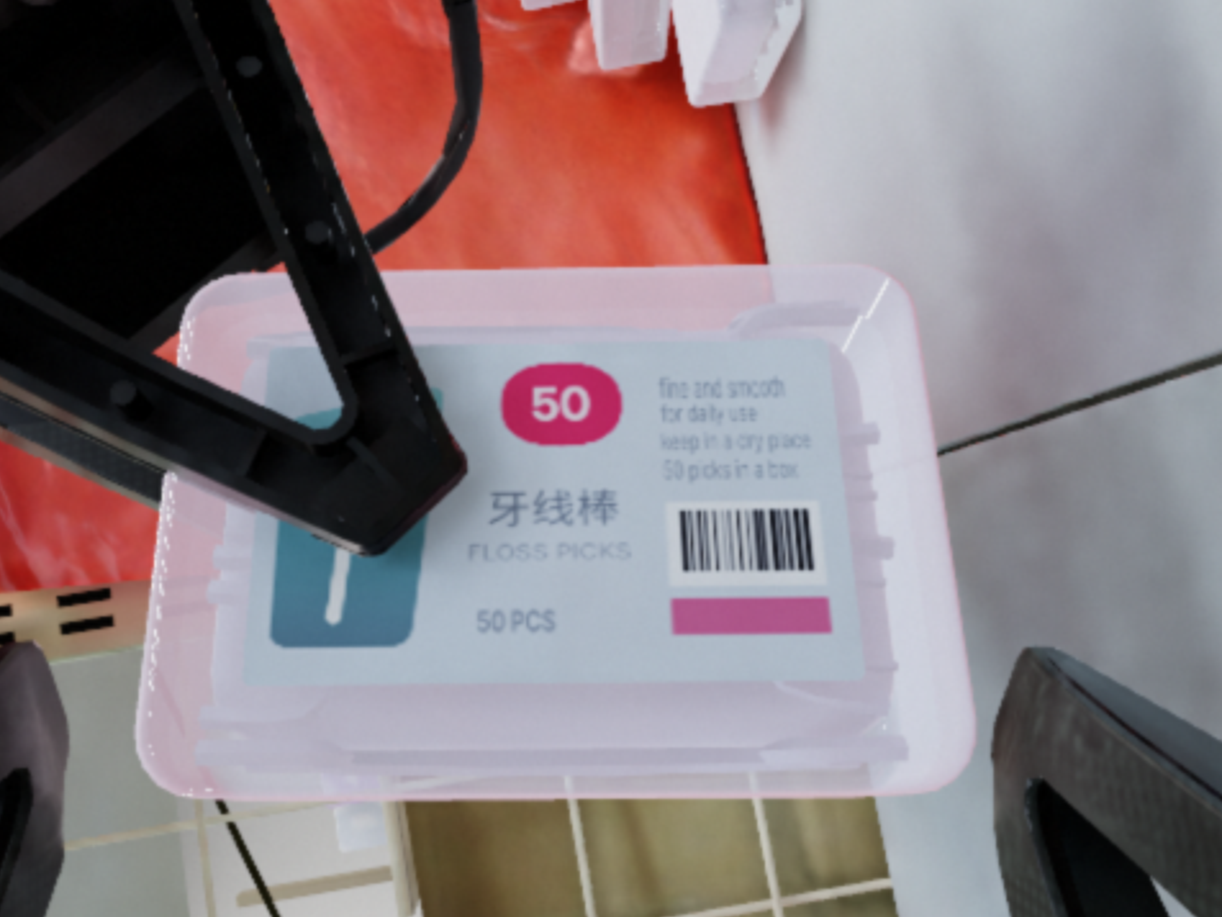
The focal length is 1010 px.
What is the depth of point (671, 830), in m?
0.376
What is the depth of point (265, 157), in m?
0.113
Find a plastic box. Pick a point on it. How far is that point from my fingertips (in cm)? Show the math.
Where the fingertips would meet: at (520, 701), depth ~ 9.9 cm
Plastic box: at (594, 540), depth ~ 10.1 cm
Forward = object depth - fingertip depth = 10.1 - 9.9 = 0.2 cm
Right of the fingertips ~ 0.7 cm
Down from the fingertips ~ -1.6 cm
Straight-line distance = sqrt(forward**2 + right**2 + down**2) = sqrt(0.2**2 + 0.7**2 + (-1.6)**2) = 1.8 cm
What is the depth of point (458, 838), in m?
0.379
